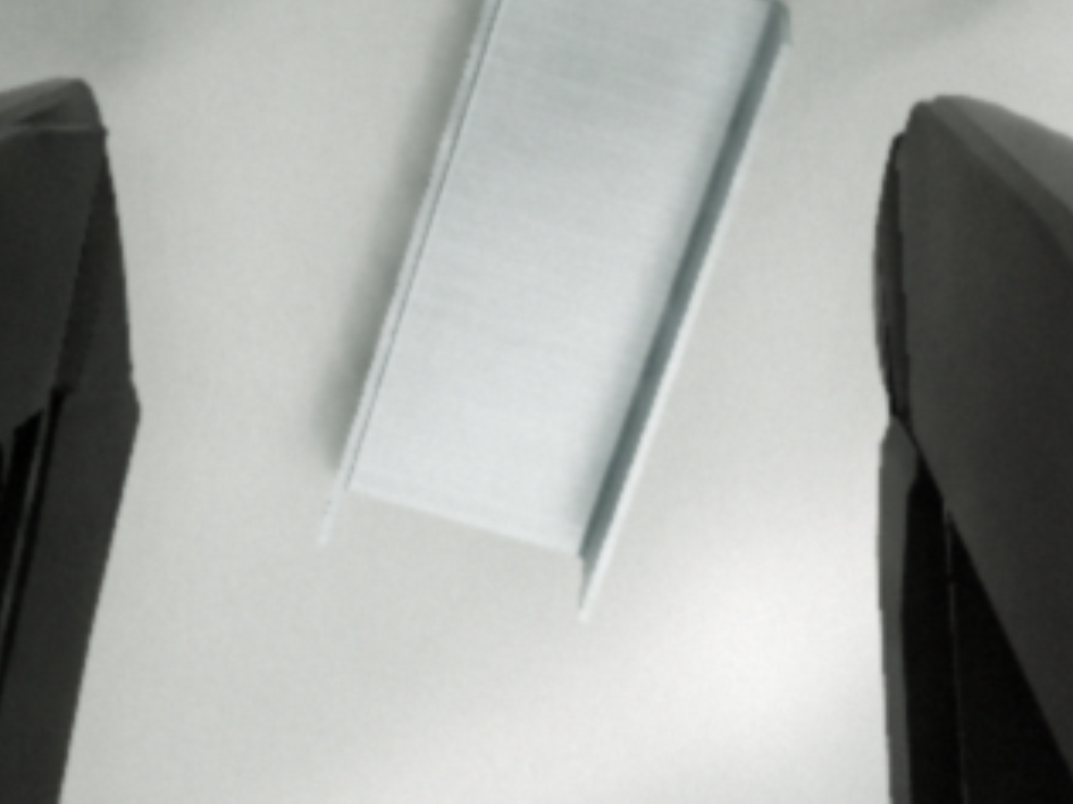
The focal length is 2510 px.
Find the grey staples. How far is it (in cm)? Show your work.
Pixel: (580, 352)
Endpoints: (412, 229), (694, 318)
Size in pixels = sqrt((694 - 412)**2 + (318 - 229)**2) = 296 px
True size ~ 1.3 cm
Distance = focal length * true size / size in pixels = 2510 * 1.3 / 296 = 11.0 cm
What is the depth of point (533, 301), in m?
0.116
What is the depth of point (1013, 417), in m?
0.059
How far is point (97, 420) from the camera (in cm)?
9.5
